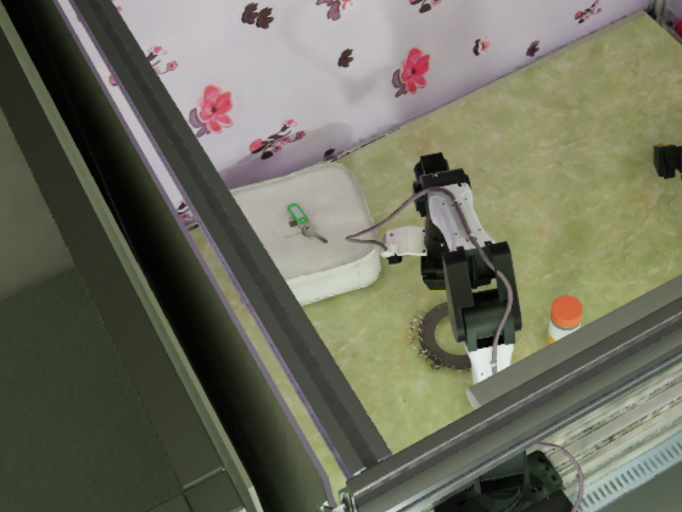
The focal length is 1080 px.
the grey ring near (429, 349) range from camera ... 186 cm
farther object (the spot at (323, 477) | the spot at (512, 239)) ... the spot at (512, 239)
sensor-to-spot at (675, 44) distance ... 223 cm
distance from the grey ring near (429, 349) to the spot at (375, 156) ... 45 cm
